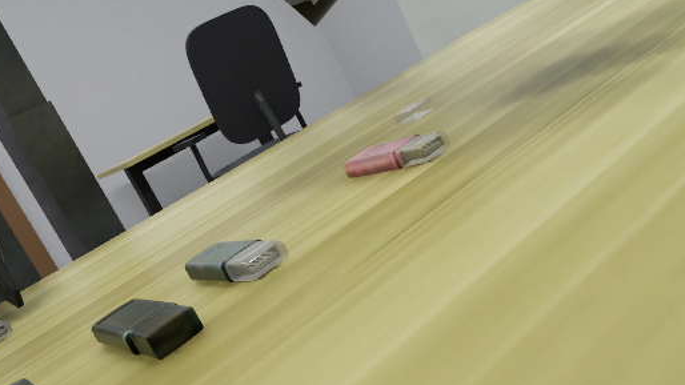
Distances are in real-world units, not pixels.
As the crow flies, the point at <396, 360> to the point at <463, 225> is 2.3 inches.
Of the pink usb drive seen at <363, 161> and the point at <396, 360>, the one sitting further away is the pink usb drive seen at <363, 161>.
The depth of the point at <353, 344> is 5.5 inches.
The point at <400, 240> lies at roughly 7.4 inches from the camera.
